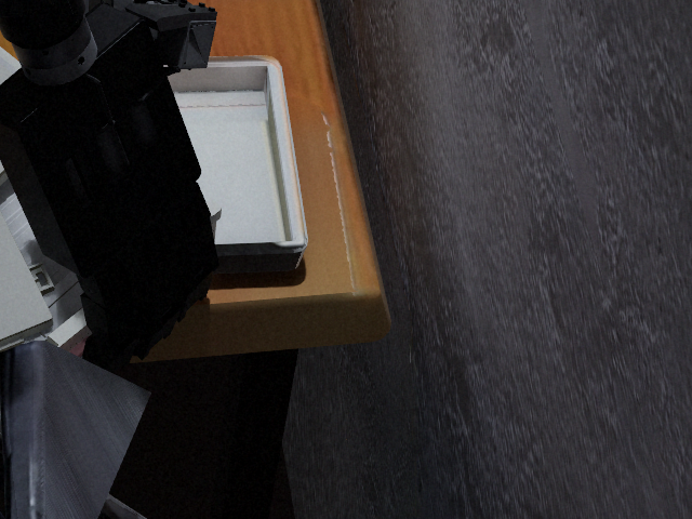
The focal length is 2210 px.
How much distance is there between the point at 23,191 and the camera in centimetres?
131.9

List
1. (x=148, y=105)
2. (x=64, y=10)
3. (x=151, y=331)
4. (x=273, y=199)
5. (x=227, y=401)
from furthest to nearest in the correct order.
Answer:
1. (x=227, y=401)
2. (x=273, y=199)
3. (x=151, y=331)
4. (x=148, y=105)
5. (x=64, y=10)

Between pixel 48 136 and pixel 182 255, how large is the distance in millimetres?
165

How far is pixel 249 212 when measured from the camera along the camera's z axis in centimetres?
167.2

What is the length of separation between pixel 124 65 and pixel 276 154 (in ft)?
1.313

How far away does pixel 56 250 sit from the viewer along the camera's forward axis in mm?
1345

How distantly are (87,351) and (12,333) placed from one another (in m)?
0.079

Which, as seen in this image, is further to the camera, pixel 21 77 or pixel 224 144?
pixel 224 144

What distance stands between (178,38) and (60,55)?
92mm

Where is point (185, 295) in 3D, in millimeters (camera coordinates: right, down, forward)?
(-106, 24, 1460)

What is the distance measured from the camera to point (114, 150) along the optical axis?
52.44 inches

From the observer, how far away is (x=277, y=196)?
1.685 metres

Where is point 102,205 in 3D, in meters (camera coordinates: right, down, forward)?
(-0.147, -0.032, 1.335)

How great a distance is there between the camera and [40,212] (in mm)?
1321

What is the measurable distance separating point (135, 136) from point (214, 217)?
21.3 centimetres

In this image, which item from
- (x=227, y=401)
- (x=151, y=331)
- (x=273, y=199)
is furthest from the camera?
(x=227, y=401)

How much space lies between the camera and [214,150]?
170.4 centimetres

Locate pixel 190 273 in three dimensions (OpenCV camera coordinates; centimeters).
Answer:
(-10.1, 0.9, 143.6)

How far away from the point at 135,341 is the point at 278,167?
28.9 centimetres

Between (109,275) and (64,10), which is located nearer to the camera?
(64,10)

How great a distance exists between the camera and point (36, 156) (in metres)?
1.278

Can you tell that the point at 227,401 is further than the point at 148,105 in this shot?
Yes

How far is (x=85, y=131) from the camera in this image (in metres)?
1.301
